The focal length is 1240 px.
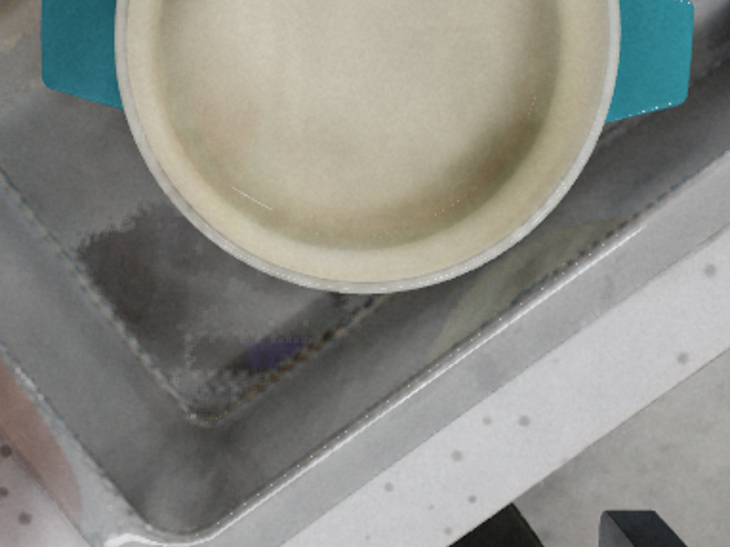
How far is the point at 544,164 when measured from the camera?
336mm

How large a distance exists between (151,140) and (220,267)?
0.069 metres

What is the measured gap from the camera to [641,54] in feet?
1.015

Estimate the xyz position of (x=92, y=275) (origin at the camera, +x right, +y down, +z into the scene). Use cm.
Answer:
(-8.2, 0.1, 36.8)

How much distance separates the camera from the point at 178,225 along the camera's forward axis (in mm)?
368

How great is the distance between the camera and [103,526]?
307mm

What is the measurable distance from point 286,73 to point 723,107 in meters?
0.121

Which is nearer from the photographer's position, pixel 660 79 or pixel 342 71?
pixel 660 79

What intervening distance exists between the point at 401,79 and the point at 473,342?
0.306 feet

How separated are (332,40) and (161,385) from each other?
11.5 centimetres

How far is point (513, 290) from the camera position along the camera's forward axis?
1.030 feet

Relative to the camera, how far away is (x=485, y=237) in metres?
0.326

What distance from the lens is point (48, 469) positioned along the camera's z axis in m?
0.304

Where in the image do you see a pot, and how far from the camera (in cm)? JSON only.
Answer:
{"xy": [427, 69], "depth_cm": 36.1}

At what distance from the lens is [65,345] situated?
33.1cm

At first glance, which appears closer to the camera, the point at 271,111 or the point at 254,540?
the point at 254,540

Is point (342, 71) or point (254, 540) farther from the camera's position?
point (342, 71)

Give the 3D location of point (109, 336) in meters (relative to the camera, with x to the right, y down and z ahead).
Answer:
(-0.075, 0.019, 0.363)
